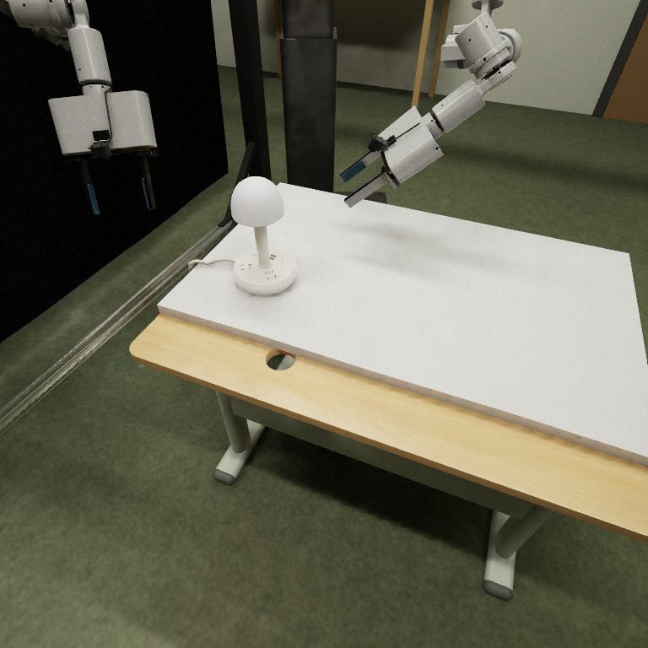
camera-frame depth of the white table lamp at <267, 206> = 0.69 metres
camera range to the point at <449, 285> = 0.82 metres
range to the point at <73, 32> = 0.70 metres
